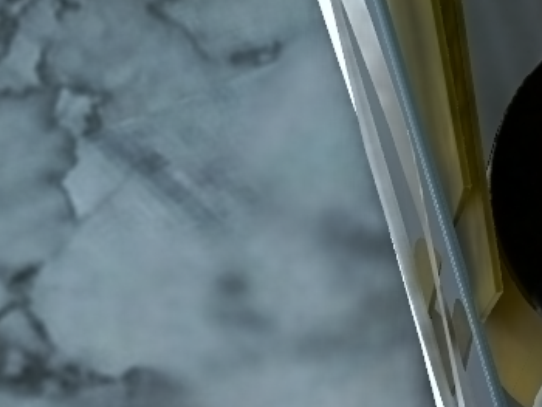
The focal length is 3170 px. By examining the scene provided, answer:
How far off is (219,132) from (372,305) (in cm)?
5.7

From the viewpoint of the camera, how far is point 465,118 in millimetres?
625

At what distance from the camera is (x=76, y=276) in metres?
0.78

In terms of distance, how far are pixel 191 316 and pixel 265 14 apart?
3.07 inches

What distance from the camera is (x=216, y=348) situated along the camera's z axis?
771 millimetres

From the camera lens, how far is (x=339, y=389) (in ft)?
2.52

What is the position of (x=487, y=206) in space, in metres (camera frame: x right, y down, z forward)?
(0.042, 0.001, 0.617)

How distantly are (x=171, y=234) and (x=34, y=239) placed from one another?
0.03 m

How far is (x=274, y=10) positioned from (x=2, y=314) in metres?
0.10

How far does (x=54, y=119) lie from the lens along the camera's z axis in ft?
2.57

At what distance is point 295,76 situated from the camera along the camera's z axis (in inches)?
30.88

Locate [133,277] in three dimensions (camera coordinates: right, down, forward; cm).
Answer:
(-3.3, 1.8, 77.5)

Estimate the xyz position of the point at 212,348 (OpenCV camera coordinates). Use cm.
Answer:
(-1.4, 3.5, 77.1)

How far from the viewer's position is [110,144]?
781 millimetres

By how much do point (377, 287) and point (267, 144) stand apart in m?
0.04

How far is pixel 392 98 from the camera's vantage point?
1.909ft

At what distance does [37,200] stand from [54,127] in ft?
0.06

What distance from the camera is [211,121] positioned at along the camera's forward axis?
2.567ft
